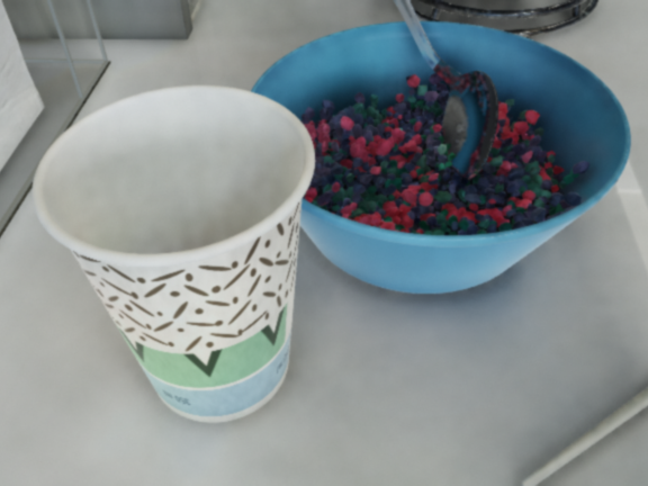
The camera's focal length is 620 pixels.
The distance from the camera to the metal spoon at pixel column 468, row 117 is 13.0 inches.
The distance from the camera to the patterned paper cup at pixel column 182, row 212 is 10.0 inches.
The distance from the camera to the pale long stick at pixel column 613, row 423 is 9.8 inches.
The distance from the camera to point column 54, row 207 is 7.5 inches.
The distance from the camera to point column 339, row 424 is 10.0 inches.
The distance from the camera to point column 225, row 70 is 17.8 inches.
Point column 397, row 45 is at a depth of 14.2 inches.
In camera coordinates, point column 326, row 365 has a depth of 10.8 inches.
